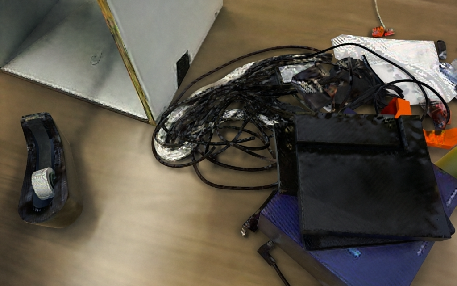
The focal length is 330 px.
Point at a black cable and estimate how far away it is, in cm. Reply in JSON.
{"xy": [262, 253], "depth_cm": 44.2}
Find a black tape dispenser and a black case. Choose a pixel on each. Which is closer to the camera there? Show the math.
Black tape dispenser: at (62, 196), depth ≈ 42.1 cm
Black case: at (386, 191), depth ≈ 36.3 cm
Depths: 36.3 < 42.1
Closer: black case
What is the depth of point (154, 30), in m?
0.423
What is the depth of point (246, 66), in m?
0.573
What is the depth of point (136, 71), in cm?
41.5
